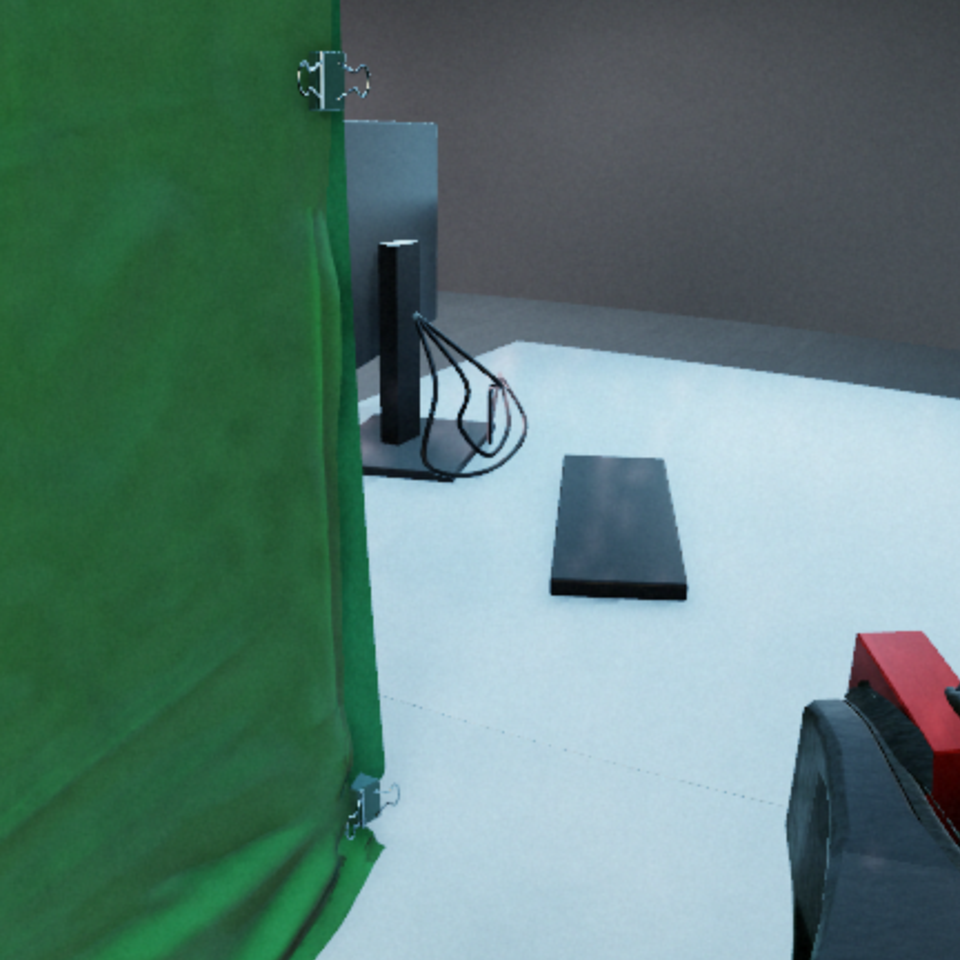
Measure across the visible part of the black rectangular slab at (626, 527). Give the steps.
True span ≈ 13.8 cm
Edges: (555, 524), (677, 530)
Apparent span = sqrt((677 - 555)^2 + (530 - 524)^2) = 122 px
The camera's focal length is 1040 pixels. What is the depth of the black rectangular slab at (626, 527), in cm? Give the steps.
Depth = focal length * true span / apparent span = 1040 * 13.8 / 122 = 117.6 cm
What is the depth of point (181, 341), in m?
0.461
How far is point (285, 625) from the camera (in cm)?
56.6
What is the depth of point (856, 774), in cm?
9.6
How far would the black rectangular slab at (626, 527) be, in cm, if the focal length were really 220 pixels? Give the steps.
Depth = focal length * true span / apparent span = 220 * 13.8 / 122 = 24.9 cm
